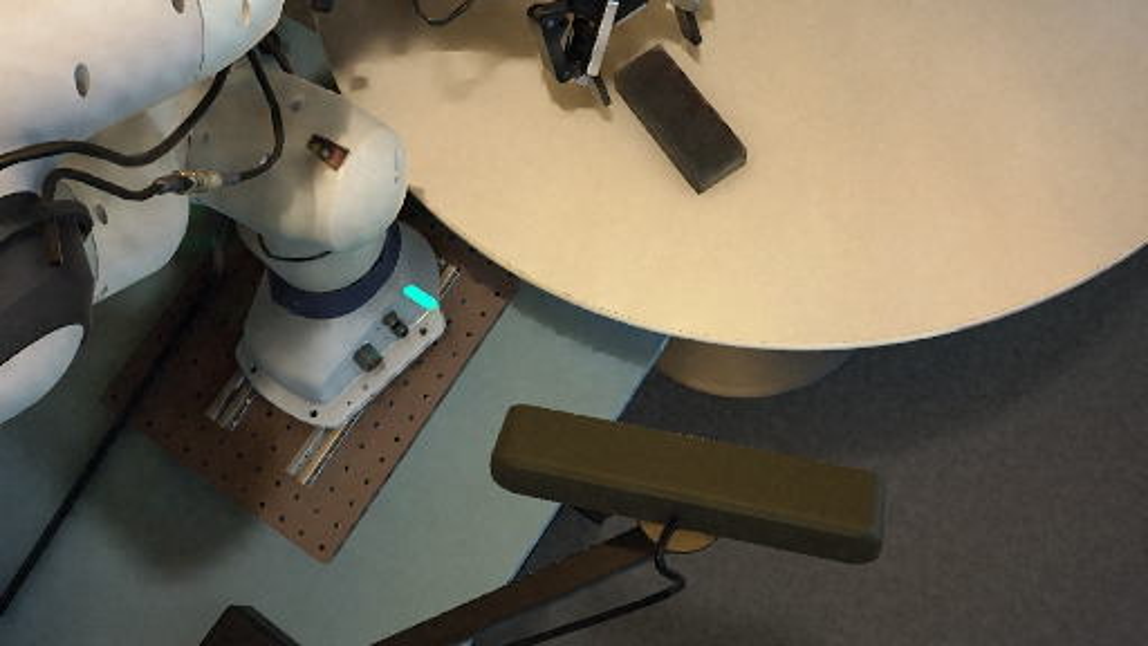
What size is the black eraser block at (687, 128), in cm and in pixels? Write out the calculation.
Actual size ≈ 12.7 cm
Edge pixels: (633, 60), (726, 176)
Apparent size = √((726 - 633)² + (176 - 60)²) = 149 px
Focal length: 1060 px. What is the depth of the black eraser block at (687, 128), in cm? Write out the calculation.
Depth = focal length · actual size / apparent size = 1060 · 12.7 / 149 = 90.3 cm
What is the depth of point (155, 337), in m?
1.111
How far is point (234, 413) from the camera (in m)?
1.055
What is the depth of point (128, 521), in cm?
107.3
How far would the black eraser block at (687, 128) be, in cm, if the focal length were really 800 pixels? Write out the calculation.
Depth = focal length · actual size / apparent size = 800 · 12.7 / 149 = 68.2 cm
